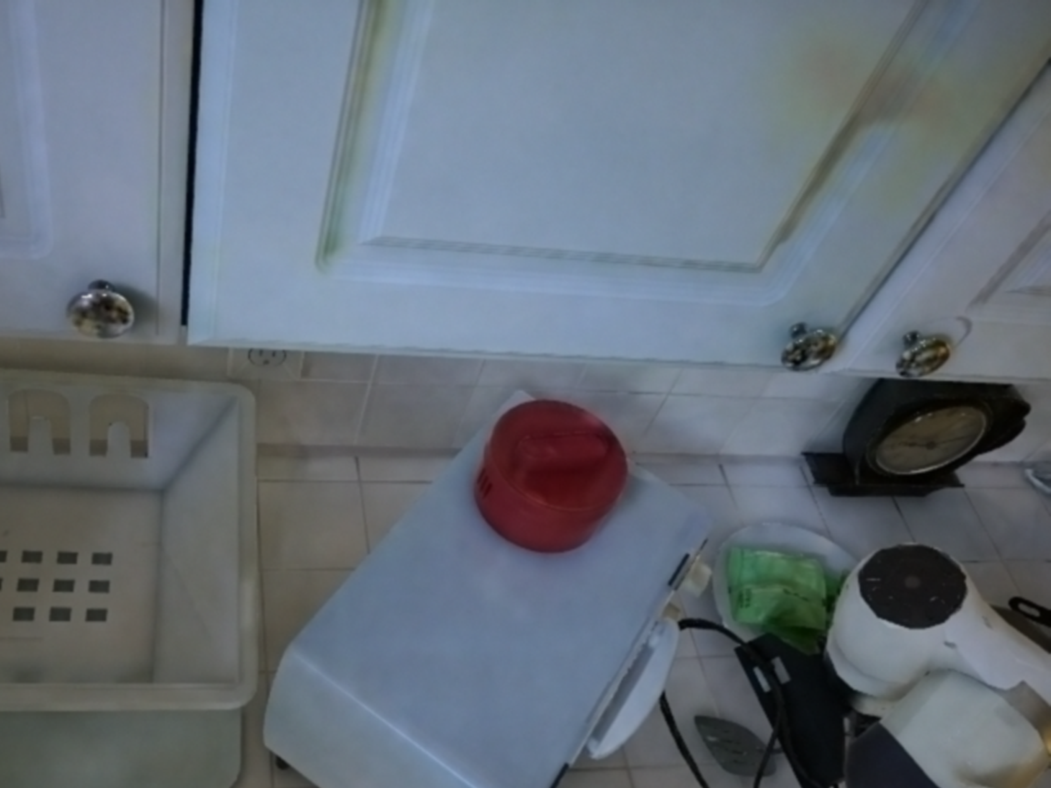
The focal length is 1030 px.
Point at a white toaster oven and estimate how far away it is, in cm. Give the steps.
Pixel: (396, 692)
Opposite edges: (379, 542), (619, 745)
Apparent size = sqrt((619 - 379)^2 + (745 - 542)^2) = 314 px
Real size ≈ 24.1 cm
Depth = focal length * real size / apparent size = 1030 * 24.1 / 314 = 79.1 cm
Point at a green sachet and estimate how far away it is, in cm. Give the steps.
Pixel: (770, 594)
Opposite edges: (727, 584), (825, 592)
Apparent size = sqrt((825 - 727)^2 + (592 - 584)^2) = 98 px
Real size ≈ 10.0 cm
Depth = focal length * real size / apparent size = 1030 * 10.0 / 98 = 105.1 cm
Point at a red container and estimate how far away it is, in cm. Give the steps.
Pixel: (525, 468)
Opposite edges: (526, 548), (574, 405)
Apparent size = sqrt((574 - 526)^2 + (548 - 405)^2) = 151 px
Real size ≈ 13.2 cm
Depth = focal length * real size / apparent size = 1030 * 13.2 / 151 = 90.0 cm
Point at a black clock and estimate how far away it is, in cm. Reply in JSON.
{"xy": [919, 419], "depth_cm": 114.6}
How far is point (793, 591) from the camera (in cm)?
108.2
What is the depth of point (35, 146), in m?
0.431
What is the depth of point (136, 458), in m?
1.006
